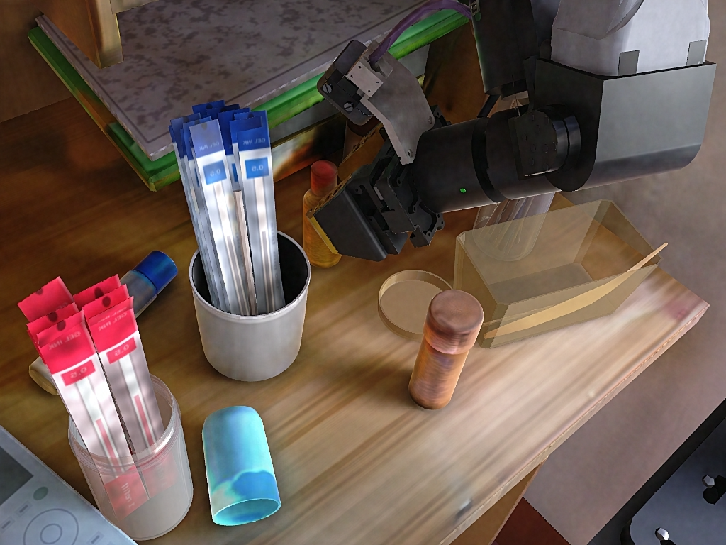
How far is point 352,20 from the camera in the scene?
0.60 meters

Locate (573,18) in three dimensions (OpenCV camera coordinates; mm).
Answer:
(103, -124, 359)

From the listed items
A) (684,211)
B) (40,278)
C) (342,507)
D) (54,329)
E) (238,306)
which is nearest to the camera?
(54,329)

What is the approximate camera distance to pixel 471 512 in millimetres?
475

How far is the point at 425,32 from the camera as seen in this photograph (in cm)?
60.0

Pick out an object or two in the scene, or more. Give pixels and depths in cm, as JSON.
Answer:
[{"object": "grey cup", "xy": [276, 335], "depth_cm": 48.0}, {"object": "clear box", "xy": [532, 254], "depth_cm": 59.4}, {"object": "pen refills", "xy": [257, 194], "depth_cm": 47.8}, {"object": "packet", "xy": [87, 399], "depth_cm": 36.4}]

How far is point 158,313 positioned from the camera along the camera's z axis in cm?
55.1

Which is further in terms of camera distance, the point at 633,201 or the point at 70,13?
the point at 633,201

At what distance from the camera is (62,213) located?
1.986 ft

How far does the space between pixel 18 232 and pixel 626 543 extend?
507mm

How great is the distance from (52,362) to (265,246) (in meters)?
0.18

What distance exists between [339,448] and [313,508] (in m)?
0.04

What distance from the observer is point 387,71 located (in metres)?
0.44

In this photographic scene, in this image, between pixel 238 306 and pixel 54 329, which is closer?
pixel 54 329

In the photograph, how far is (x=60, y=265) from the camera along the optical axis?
571mm

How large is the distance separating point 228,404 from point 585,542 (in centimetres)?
73.7

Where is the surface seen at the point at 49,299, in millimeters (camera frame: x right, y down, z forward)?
(-147, 12, 344)

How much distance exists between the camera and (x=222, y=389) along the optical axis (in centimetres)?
51.5
